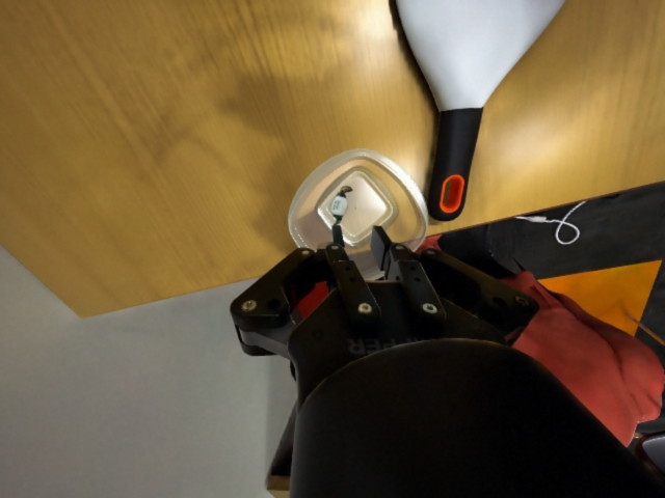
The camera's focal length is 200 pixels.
1. What depth does the camera see the spot at [641, 351] at? Roughly is fine. Reply in plain English.
The spot at [641, 351] has a depth from the camera of 0.24 m.
2. quick q: the spot at [58, 20] under 0.12 m from the cam?
Nope
3. Let me know the depth of the candy at [338, 209]. Roughly is fine. Reply in plain English.
From the lens, the candy at [338, 209] is about 0.23 m away.
